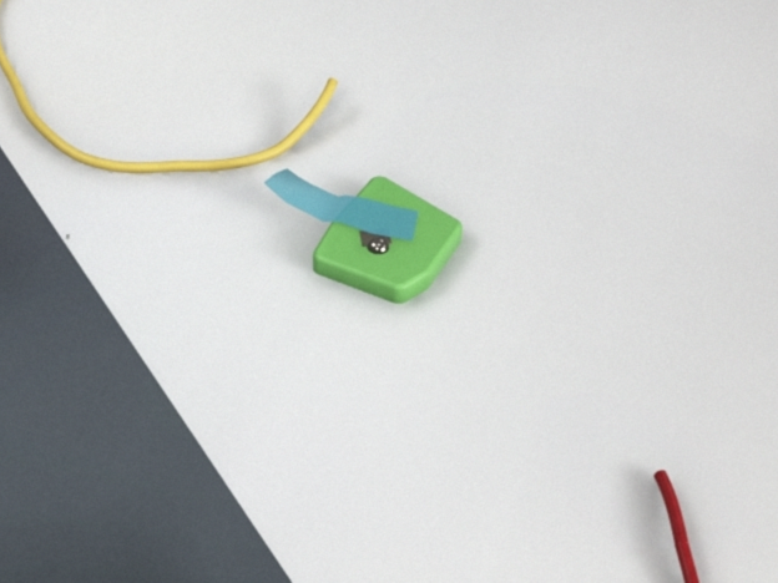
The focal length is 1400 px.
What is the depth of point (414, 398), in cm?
41.8
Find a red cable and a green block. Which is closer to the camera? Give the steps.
Red cable: pixel (668, 496), depth ≈ 38.3 cm
Green block: pixel (407, 246), depth ≈ 46.0 cm
Depths: 38.3 < 46.0
Closer to the camera: red cable
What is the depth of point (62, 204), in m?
0.487
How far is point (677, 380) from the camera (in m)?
0.425
